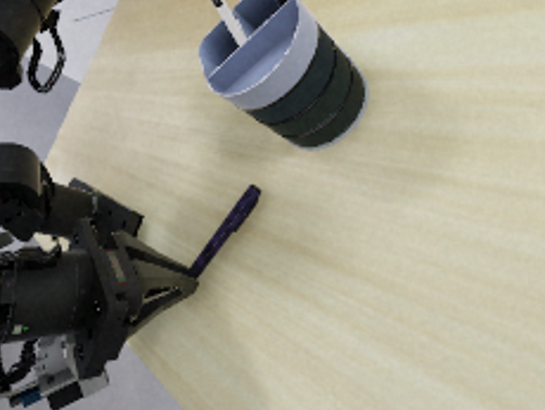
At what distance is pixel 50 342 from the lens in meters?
0.275

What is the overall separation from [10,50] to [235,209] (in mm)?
222

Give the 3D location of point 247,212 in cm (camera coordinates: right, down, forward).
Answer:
(-2.7, 0.3, 31.1)

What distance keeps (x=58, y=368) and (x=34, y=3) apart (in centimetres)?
30.1

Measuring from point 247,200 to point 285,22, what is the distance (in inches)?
5.77

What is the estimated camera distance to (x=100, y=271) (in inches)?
9.65

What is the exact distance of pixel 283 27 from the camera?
22.4 cm

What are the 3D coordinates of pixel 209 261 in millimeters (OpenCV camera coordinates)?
(-62, 47, 325)

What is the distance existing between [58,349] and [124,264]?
3.58 inches

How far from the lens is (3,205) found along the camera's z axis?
333mm

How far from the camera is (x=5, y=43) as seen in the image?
0.799 ft

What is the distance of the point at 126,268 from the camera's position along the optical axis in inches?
10.12

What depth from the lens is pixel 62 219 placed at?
398 millimetres

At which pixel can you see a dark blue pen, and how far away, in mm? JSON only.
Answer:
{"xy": [214, 245], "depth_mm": 318}

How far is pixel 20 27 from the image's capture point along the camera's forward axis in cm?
24.9
